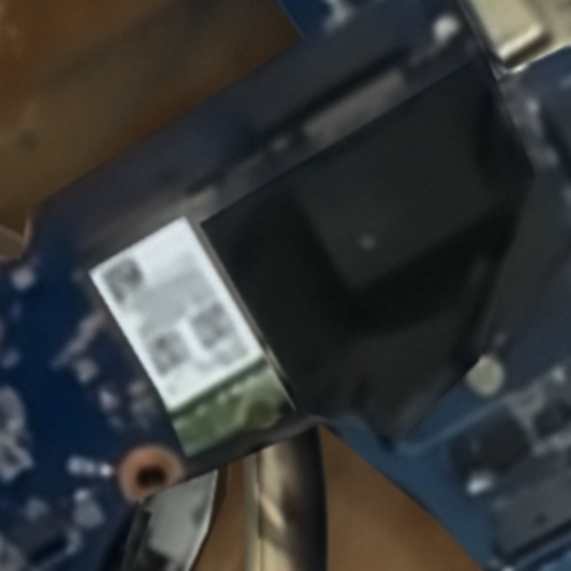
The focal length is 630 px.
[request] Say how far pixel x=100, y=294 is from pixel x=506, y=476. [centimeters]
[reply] around 5.8 centimeters
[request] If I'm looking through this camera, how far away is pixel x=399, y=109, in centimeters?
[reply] around 7.8 centimeters
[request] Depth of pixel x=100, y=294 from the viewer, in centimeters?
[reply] around 8.1 centimeters
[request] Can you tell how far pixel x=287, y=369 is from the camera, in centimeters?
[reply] around 7.9 centimeters
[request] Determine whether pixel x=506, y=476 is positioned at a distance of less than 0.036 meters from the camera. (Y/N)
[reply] N
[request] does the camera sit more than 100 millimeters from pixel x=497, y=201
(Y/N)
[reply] N
